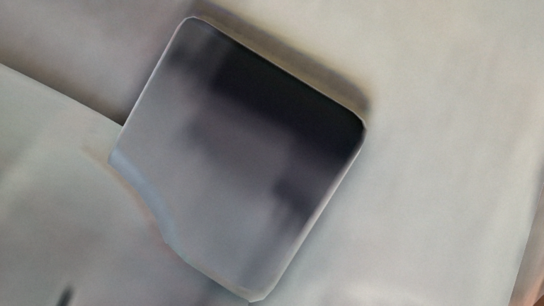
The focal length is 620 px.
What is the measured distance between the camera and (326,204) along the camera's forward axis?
172 mm

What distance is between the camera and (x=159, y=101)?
0.175 meters

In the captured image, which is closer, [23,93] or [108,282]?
[108,282]

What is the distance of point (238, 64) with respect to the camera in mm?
181

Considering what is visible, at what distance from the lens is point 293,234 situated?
161 mm

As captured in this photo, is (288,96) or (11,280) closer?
(11,280)

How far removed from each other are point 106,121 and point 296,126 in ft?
0.182

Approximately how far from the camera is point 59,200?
0.156m

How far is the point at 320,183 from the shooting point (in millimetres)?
167

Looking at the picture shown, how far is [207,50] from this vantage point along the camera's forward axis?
183 millimetres

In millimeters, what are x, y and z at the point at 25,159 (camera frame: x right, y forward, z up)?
(-64, 161, -2)

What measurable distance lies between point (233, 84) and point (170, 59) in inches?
0.80

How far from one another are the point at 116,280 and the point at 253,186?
0.140ft

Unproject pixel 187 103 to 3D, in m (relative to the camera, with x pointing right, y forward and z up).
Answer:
(-0.024, 0.175, 0.014)

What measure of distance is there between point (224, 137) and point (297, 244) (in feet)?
0.118

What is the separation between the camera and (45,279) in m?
0.147

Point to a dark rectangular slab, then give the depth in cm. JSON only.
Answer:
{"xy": [213, 149], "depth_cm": 17.0}

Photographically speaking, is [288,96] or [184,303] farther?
[288,96]
